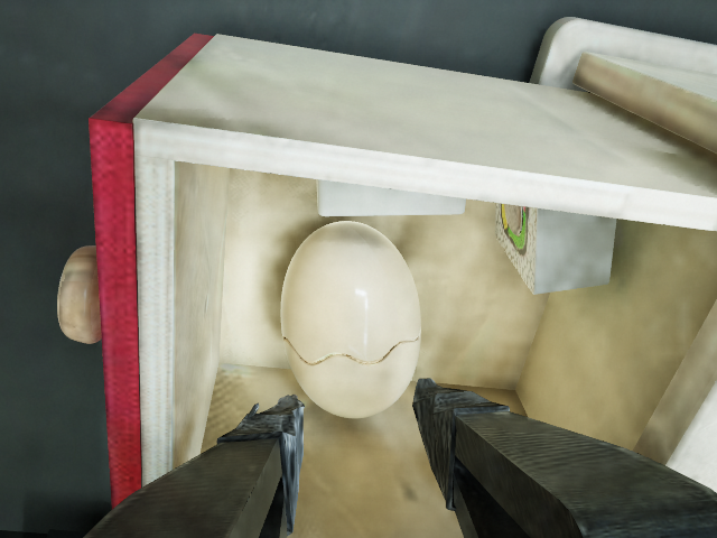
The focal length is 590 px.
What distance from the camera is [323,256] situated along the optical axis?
159 millimetres

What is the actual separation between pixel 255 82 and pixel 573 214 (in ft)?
0.276

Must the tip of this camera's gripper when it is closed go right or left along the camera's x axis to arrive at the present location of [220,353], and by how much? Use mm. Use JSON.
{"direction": "left", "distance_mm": 48}

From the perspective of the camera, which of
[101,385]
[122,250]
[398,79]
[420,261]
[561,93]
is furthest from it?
[101,385]

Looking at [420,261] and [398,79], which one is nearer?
[398,79]

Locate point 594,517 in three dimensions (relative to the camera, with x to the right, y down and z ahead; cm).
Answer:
(2.8, 3.0, 7.2)

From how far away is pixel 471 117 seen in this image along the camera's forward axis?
0.119 meters

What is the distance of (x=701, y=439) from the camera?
10.5cm

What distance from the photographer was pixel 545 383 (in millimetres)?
201

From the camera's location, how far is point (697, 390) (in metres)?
0.102

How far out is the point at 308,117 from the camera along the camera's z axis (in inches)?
3.86

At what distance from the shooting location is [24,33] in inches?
6.30

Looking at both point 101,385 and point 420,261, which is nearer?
point 420,261

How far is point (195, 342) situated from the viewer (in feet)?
0.435

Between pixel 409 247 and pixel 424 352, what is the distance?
0.043 m

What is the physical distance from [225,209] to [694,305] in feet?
0.408

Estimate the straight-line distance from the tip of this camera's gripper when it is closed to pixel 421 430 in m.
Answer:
0.019

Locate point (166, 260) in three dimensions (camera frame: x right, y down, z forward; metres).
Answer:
(-0.030, -0.001, 0.093)

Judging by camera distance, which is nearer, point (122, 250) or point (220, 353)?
point (122, 250)

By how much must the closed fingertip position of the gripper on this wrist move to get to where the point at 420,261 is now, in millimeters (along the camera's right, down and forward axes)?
(21, -35, 47)

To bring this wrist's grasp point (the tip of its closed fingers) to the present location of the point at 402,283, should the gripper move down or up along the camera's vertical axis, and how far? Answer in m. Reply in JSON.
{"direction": "up", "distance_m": 0.029}

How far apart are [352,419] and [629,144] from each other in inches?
4.68

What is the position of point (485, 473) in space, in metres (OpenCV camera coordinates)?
(0.022, 0.035, 0.103)

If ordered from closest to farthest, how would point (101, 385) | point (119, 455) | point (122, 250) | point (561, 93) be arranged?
1. point (122, 250)
2. point (119, 455)
3. point (561, 93)
4. point (101, 385)

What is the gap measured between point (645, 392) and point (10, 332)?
7.95 inches

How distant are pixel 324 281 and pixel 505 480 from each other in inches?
3.05

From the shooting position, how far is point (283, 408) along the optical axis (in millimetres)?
138
